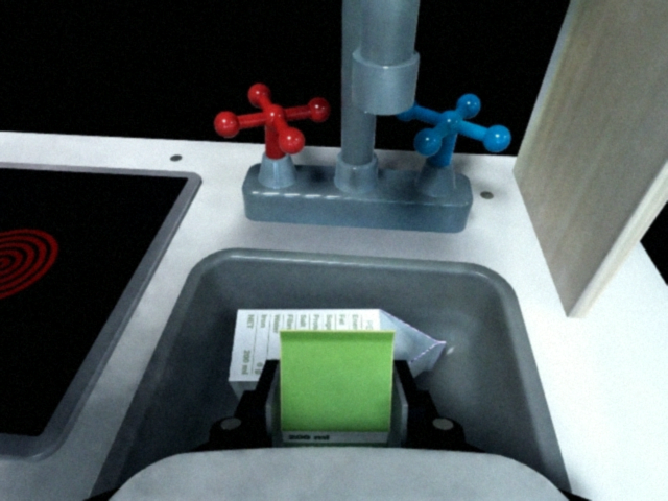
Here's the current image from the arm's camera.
Input: I'd like to know the distance between the faucet spout at [366, 52] and the blue faucet handle at [470, 104]. Report lengths in meters.
Output: The distance is about 0.109 meters.
Input: Next: depth of the surface at [24, 396] minus depth of the faucet spout at [366, 52]. Report lengths in meters.
Output: 0.035 meters.
Input: Estimate the real-world distance between the red faucet handle at [289, 142] and the surface at [516, 172]. Report lengths in meters.
Output: They're about 0.159 meters apart.
